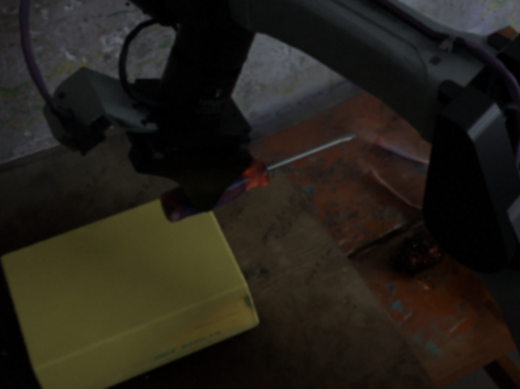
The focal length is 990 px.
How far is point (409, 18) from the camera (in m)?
0.608
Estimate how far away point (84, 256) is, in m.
0.904
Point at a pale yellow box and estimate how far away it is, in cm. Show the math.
Location: (168, 287)
Endpoints: (22, 335), (230, 249)
Size in the image = sqrt((230 - 22)^2 + (335 - 249)^2) = 225 px
True size: about 19.4 cm
Depth = focal length * true size / size in the image = 990 * 19.4 / 225 = 85.4 cm
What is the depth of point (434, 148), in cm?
57.9
